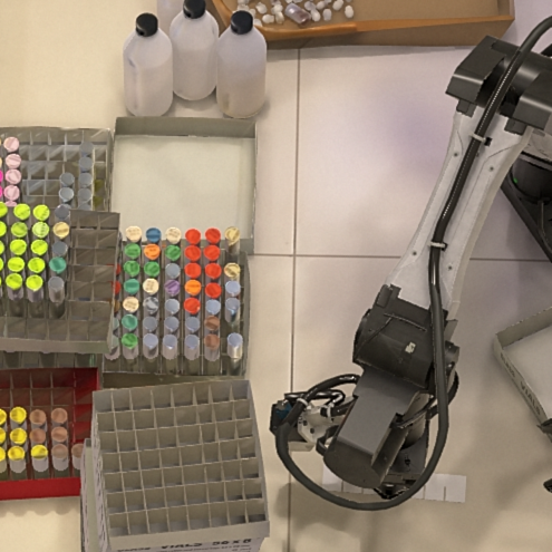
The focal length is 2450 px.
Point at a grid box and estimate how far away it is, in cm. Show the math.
Position in the image: (184, 464)
Endpoints: (101, 471), (261, 456)
Apparent span = √((261 − 101)² + (471 − 456)²) = 161 px
Real span ≈ 14.5 cm
Distance from the camera = focal length × real span ÷ apparent span = 2450 × 14.5 ÷ 161 = 220.7 cm
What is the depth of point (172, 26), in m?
2.547
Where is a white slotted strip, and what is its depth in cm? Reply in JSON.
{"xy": [435, 492], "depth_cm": 238.7}
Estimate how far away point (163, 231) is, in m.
2.549
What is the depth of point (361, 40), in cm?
262.7
